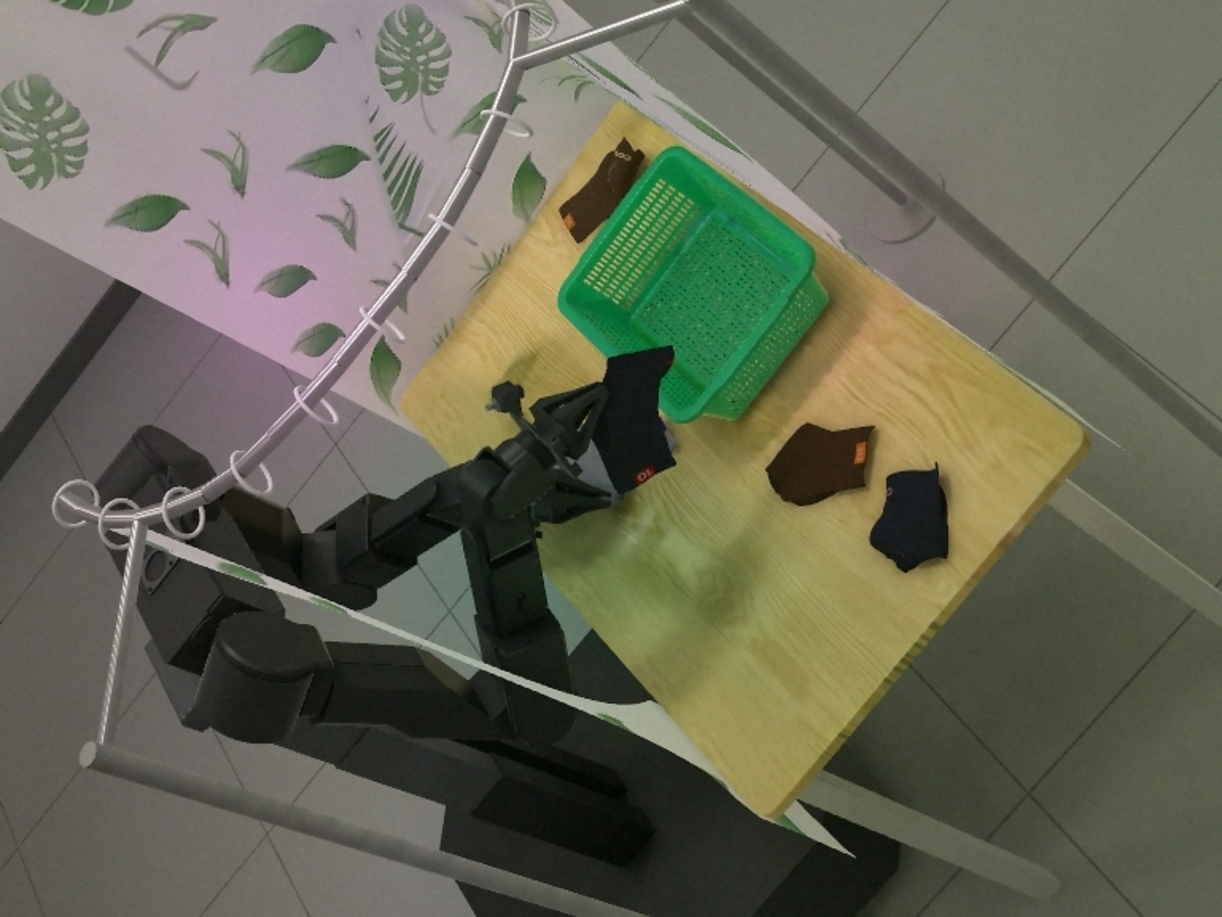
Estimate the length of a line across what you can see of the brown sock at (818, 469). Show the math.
True size ~ 9.4 cm
Opposite edges: (817, 502), (821, 428)
Size in pixels = sqrt((821 - 817)**2 + (502 - 428)**2) = 74 px
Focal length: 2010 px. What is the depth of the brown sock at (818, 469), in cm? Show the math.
Depth = focal length * true size / size in pixels = 2010 * 9.4 / 74 = 255.3 cm
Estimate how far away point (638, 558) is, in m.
2.62
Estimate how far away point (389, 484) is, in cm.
417.4
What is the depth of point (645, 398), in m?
2.40
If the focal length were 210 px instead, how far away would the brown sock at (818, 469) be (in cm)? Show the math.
Depth = focal length * true size / size in pixels = 210 * 9.4 / 74 = 26.7 cm
